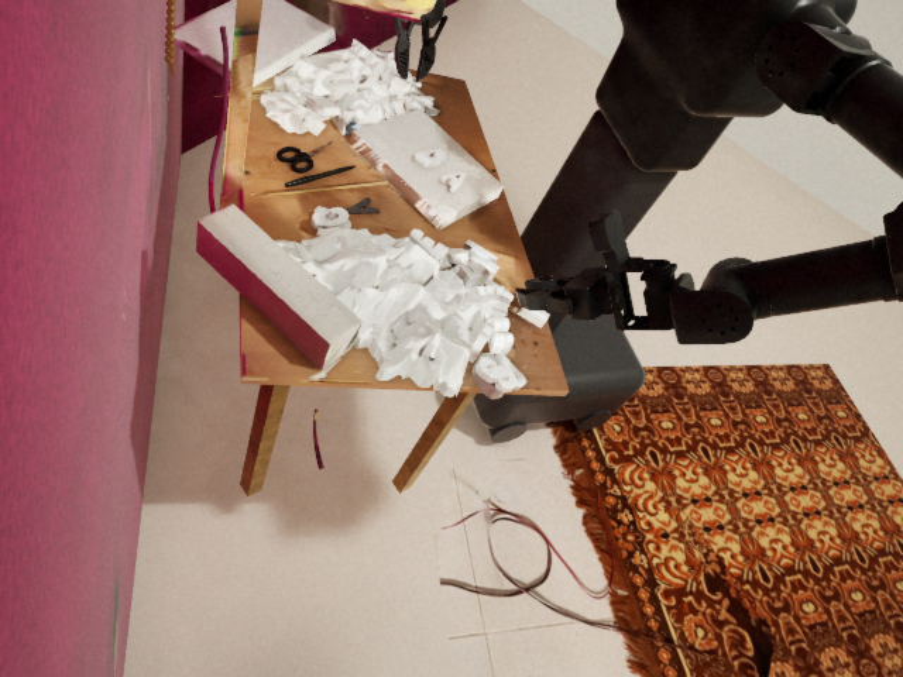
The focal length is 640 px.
To pick up the long rectangular block @ (249, 275), how wide is it across (cm)? Answer in JSON.
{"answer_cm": 8.9}
How far from the camera would you say the long rectangular block @ (249, 275) is (cm)? Answer in JSON.
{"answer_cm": 89.0}
Need the long rectangular block @ (249, 275)'s length. Measure in cm. Answer in JSON.
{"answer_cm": 27.5}
